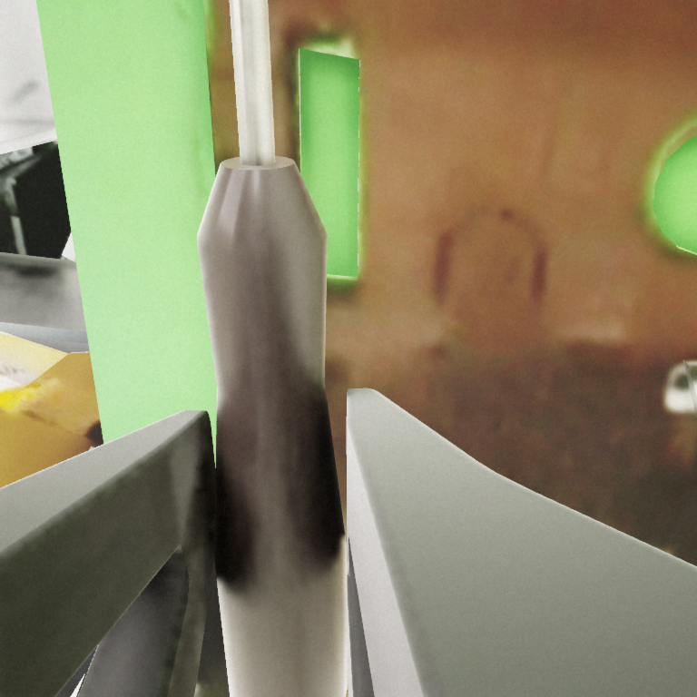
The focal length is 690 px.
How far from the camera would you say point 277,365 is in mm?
58

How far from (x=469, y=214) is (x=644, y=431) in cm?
5.8

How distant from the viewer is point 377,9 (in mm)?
104

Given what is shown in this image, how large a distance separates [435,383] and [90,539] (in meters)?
0.10

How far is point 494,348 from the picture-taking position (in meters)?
0.13

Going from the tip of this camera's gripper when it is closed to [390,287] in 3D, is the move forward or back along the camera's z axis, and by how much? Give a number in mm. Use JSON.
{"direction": "forward", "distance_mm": 50}

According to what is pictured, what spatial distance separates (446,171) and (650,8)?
0.04 metres

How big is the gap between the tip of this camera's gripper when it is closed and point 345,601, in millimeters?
18

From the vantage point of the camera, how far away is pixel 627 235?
0.391 feet

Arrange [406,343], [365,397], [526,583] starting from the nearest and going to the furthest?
[526,583]
[365,397]
[406,343]

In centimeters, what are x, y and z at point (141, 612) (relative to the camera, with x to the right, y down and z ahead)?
(-1.8, 2.3, 6.0)

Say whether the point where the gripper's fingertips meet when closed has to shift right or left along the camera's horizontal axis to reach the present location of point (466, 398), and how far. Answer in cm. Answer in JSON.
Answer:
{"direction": "right", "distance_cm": 3.0}

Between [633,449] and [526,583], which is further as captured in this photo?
[633,449]

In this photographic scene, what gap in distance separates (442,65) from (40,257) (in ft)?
2.39

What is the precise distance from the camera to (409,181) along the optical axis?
0.378 ft

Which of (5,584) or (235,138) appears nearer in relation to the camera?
(5,584)

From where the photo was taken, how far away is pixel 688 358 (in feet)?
0.43

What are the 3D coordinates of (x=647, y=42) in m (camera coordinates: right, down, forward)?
(0.046, -0.047, 0.106)

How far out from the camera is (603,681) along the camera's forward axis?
0.02m

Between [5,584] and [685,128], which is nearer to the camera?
[5,584]

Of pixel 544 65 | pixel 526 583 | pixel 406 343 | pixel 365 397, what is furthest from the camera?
pixel 406 343

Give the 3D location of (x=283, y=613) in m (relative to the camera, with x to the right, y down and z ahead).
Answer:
(-0.006, 0.026, 0.068)

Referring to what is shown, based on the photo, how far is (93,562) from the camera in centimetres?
4.1

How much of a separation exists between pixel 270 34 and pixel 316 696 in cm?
9.1

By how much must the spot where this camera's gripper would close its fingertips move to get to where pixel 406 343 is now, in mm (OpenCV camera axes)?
(18, -12, 55)

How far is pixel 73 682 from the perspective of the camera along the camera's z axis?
0.53m

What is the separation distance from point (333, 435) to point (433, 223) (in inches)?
1.83
